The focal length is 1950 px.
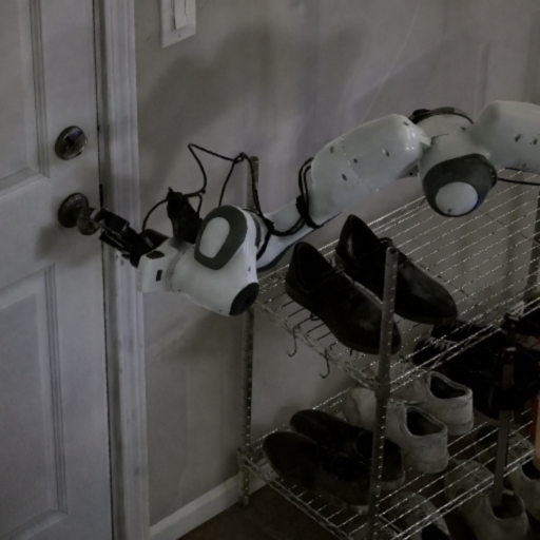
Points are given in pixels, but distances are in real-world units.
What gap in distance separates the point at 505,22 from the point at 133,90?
3.486 ft

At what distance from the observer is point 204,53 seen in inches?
138.20

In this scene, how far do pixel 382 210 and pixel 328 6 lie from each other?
1.910 feet

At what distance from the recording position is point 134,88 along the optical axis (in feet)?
11.153

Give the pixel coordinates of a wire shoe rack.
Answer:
[248,329]

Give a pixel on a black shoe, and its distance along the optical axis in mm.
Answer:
(286, 457), 4037 mm

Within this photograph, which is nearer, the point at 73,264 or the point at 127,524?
the point at 73,264

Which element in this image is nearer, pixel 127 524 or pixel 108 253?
pixel 108 253

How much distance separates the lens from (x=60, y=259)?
3499 millimetres

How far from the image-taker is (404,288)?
377.8 cm

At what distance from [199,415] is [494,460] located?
70.3 centimetres

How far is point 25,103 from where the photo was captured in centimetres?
326.8

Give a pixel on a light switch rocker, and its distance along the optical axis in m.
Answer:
[178,4], 3.393 m

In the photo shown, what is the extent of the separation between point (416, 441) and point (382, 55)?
0.804 meters

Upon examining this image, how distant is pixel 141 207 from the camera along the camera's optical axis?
3580 millimetres

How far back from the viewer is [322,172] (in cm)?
319.1

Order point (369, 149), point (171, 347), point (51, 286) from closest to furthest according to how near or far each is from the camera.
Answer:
point (369, 149), point (51, 286), point (171, 347)

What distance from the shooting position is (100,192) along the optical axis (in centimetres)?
349.5

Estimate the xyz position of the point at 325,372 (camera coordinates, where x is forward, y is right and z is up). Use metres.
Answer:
(4.253, 0.121, -0.224)

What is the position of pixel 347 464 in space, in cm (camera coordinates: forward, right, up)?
(402.7, 16.0, -40.2)
